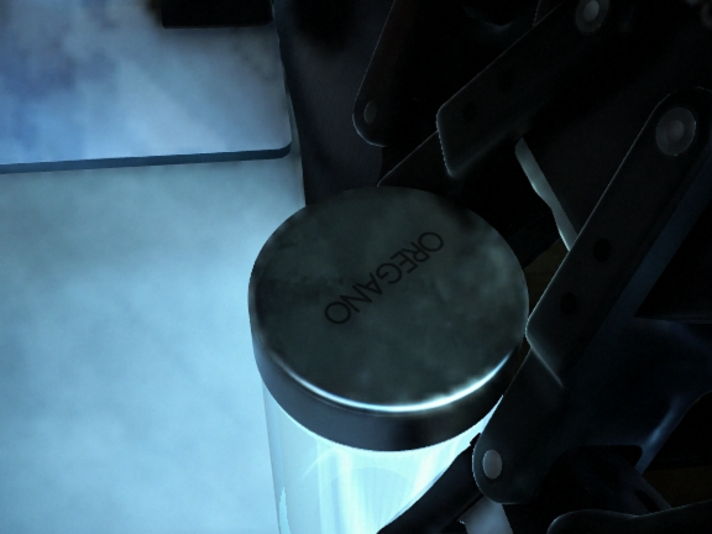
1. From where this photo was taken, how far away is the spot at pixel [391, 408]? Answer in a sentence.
I'd say 14.2 centimeters.
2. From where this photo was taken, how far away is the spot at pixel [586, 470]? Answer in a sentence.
I'd say 14.7 centimeters.
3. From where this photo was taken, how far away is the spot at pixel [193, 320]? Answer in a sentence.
I'd say 36.6 centimeters.
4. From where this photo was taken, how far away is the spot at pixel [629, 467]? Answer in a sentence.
I'd say 15.3 centimeters.
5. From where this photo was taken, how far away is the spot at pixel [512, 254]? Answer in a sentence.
I'd say 16.0 centimeters.
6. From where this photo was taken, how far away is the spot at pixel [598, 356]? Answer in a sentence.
I'd say 13.6 centimeters.
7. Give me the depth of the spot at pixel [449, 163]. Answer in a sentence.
Its depth is about 16.2 centimeters.
